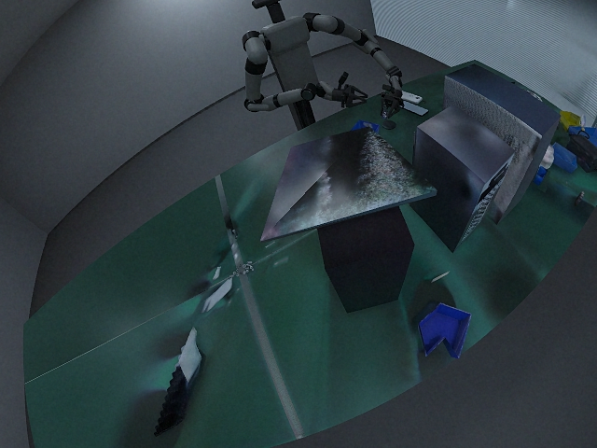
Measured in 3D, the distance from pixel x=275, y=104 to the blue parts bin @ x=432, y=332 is 108.9 cm.
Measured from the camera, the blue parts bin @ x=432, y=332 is 62.7 cm away.
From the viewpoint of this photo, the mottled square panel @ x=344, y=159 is 57.3 cm away.
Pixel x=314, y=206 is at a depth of 52.2 cm.
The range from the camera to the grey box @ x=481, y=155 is 49.0 cm.
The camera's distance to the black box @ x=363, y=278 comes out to 51.9 cm.
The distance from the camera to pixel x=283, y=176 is 59.4 cm.
